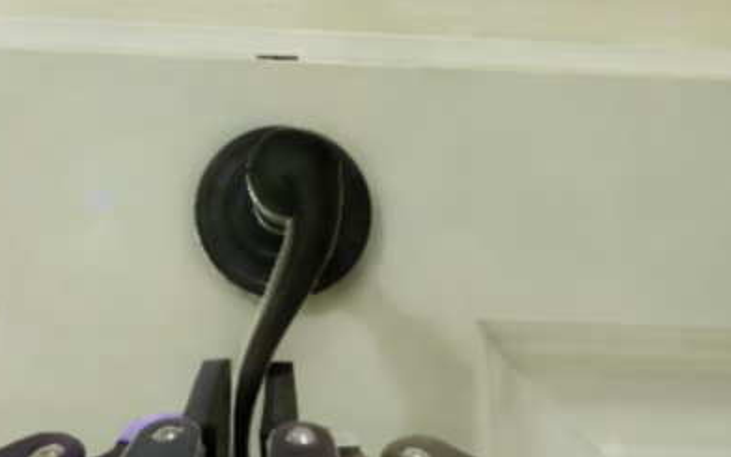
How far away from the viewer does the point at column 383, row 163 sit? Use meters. Its depth is about 0.189 m.
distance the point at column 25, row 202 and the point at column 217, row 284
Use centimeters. That's roughly 7.8 cm.
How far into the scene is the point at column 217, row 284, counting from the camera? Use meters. It's 0.167 m away.
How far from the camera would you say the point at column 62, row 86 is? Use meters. The depth is 0.167 m.
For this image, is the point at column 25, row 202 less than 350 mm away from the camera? Yep
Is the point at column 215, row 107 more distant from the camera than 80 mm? Yep
